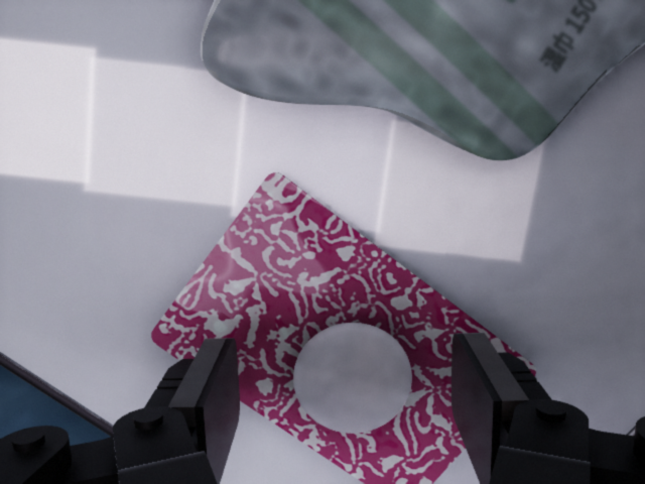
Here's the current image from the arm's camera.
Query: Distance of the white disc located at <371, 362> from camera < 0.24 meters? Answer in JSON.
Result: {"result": true}
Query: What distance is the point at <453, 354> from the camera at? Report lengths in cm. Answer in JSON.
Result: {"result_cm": 15.3}
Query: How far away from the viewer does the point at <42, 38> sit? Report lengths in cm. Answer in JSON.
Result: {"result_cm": 15.2}
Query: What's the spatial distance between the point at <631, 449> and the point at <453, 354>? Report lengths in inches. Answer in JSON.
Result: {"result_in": 2.0}
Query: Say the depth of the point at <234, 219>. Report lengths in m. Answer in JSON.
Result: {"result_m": 0.161}
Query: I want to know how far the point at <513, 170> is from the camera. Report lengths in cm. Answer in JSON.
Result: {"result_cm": 15.8}
